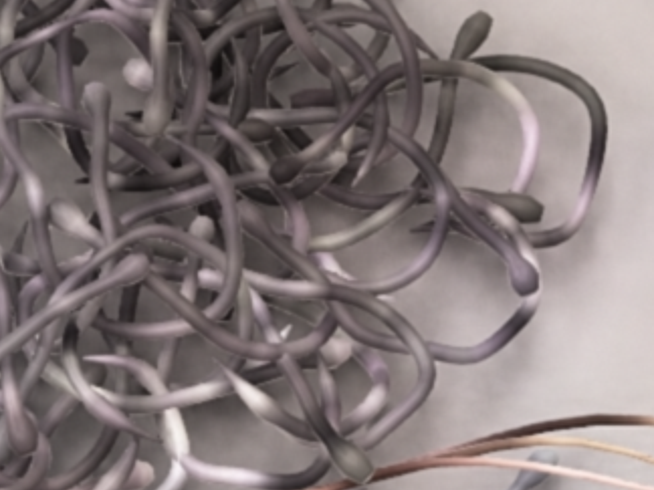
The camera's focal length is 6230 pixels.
| d(pixel (424, 317), pixel (63, 317)) (inches) | 1.4 |
| depth reading for pixel (71, 79) (inches) | 23.5 |
| lens-to-pixel (428, 103) distance (inches) | 24.4 |
| range pixel (71, 79) to pixel (17, 277) (inches) | 0.8 |
